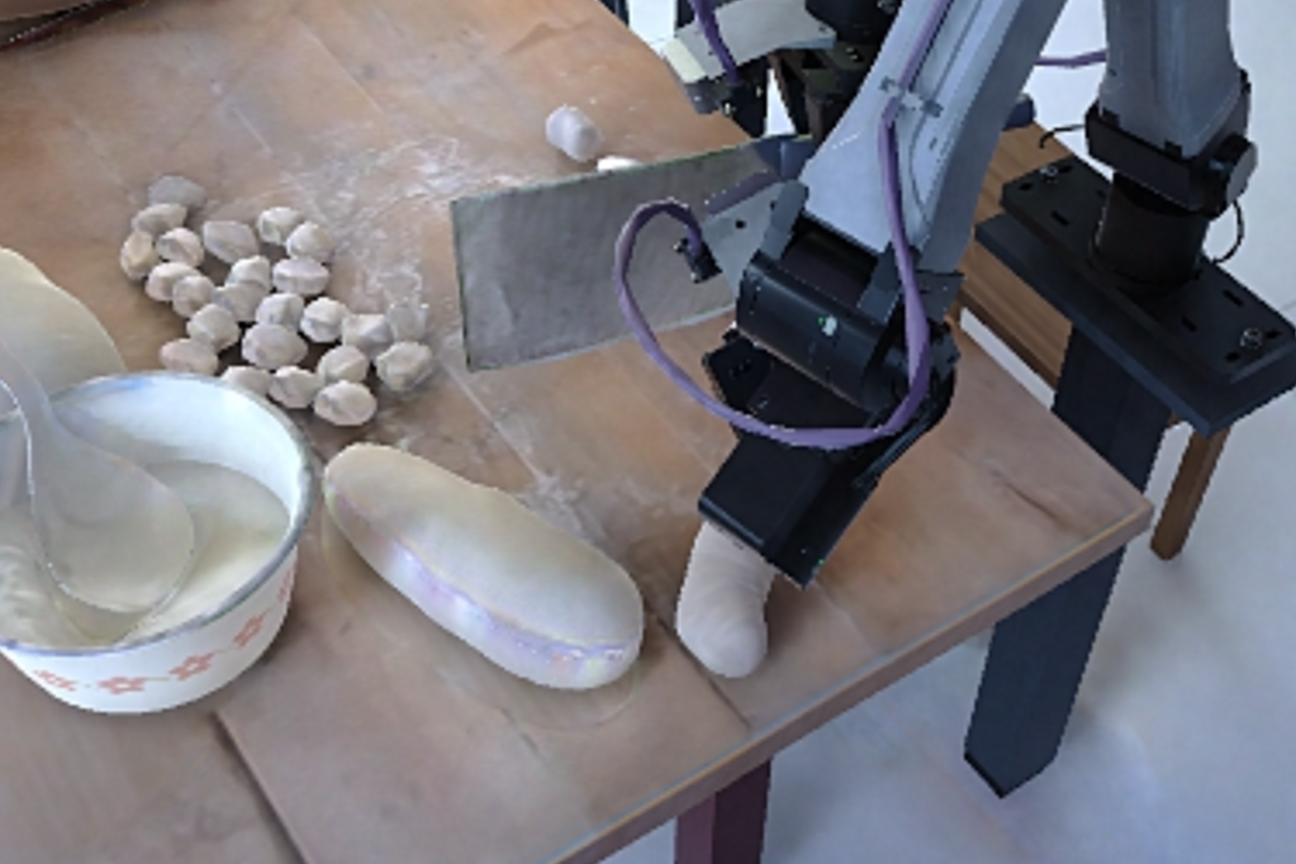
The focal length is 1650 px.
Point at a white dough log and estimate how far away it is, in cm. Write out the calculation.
Pixel: (489, 558)
Edge pixels: (439, 625), (519, 505)
Size in the image = sqrt((519 - 439)**2 + (625 - 505)**2) = 144 px
True size ~ 7.2 cm
Distance = focal length * true size / size in the image = 1650 * 7.2 / 144 = 82.5 cm
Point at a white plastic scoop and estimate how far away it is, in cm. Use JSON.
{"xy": [84, 495], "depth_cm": 79.7}
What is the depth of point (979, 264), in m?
1.410
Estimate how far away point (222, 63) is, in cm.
112.1
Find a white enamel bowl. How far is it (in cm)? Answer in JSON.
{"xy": [216, 437], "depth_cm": 82.2}
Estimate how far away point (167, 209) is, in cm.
99.0
